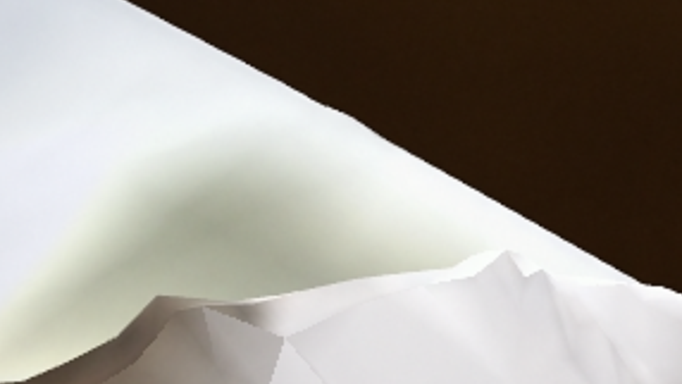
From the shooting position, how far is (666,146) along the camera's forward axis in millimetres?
593

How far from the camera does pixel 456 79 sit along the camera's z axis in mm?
705

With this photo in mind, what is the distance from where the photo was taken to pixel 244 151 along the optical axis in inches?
12.78

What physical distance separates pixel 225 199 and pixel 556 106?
0.369 meters

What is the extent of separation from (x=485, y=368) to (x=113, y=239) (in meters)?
0.166

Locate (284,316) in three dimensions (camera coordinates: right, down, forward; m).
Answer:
(-0.007, 0.015, 0.145)

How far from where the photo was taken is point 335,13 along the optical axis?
30.13 inches

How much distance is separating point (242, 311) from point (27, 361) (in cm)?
15.2

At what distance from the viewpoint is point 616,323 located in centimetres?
18.3

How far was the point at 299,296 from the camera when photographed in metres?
0.147

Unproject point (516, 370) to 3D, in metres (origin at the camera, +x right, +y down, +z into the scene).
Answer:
(0.025, 0.025, 0.163)

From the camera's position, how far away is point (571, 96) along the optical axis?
0.629 meters

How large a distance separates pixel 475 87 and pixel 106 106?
0.381 m

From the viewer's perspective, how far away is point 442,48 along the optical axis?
69.6 centimetres

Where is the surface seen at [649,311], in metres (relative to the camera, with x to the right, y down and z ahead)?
(0.052, 0.020, 0.191)

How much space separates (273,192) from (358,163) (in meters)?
0.024

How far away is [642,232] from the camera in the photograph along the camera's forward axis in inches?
25.60
